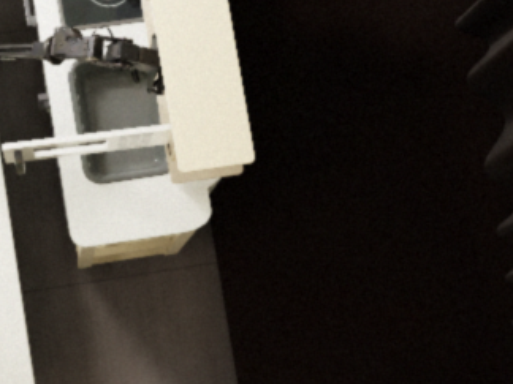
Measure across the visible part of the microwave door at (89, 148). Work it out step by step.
Actual size ≈ 26.7 cm
Edges: (5, 159), (167, 139)
Size in pixels = √((167 − 5)² + (159 − 139)²) = 163 px
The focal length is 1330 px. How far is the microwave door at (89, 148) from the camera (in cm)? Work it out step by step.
Depth = focal length × actual size / size in pixels = 1330 × 26.7 / 163 = 217.9 cm
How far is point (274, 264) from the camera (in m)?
3.043
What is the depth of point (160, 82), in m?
2.177
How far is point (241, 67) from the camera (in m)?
3.097
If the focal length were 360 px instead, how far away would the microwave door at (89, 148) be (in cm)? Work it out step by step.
Depth = focal length × actual size / size in pixels = 360 × 26.7 / 163 = 59.0 cm
